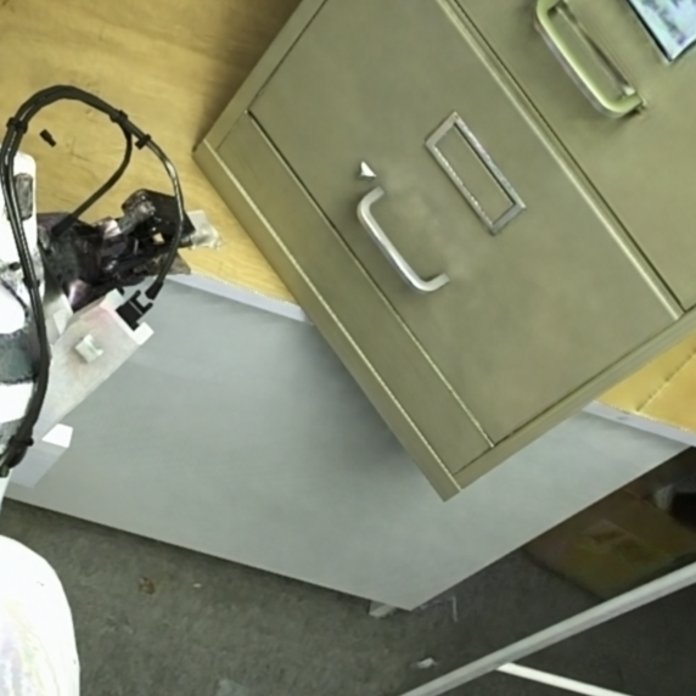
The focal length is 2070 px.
Q: Could you estimate how far the point at x=256, y=471 is from the camera? [m] No need to be exact. Leave out the unit.
A: 2.3
Q: Give the depth of the point at x=259, y=359 relative to the camera. [m] No need to be exact. Leave out the unit.
A: 2.0
Q: Tell me how far into the scene the point at x=136, y=13 sits, measured from the camera. [m] No need to be exact. Leave out the unit.
A: 1.9
Q: How far do you reckon the point at x=220, y=28 is from the point at x=259, y=359? [m] No need to be exact. Leave out the unit.
A: 0.3
Q: Tell me how far it is between the point at x=222, y=74 and the point at x=136, y=13. [m] No need to be exact. Leave out the unit.
A: 0.1
